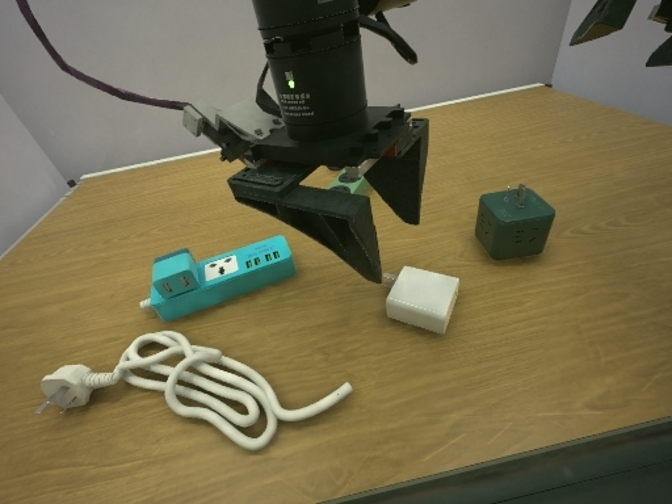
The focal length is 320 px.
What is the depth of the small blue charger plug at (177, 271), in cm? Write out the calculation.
Physical span ≈ 4.7 cm
Edge pixels: (152, 281), (196, 265)
Span in pixels = sqrt((196 - 152)^2 + (281 - 265)^2) = 47 px
Depth = focal length * physical span / span in pixels = 320 * 4.7 / 47 = 32.0 cm
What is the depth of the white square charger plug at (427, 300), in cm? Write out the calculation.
Physical span ≈ 5.7 cm
Edge pixels: (391, 291), (454, 307)
Span in pixels = sqrt((454 - 391)^2 + (307 - 291)^2) = 65 px
Depth = focal length * physical span / span in pixels = 320 * 5.7 / 65 = 28.1 cm
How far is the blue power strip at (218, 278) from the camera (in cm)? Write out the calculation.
Physical span ≈ 17.4 cm
Edge pixels: (140, 307), (291, 252)
Span in pixels = sqrt((291 - 140)^2 + (307 - 252)^2) = 161 px
Depth = focal length * physical span / span in pixels = 320 * 17.4 / 161 = 34.6 cm
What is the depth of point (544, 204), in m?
0.322
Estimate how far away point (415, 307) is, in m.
0.284
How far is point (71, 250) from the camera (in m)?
0.503
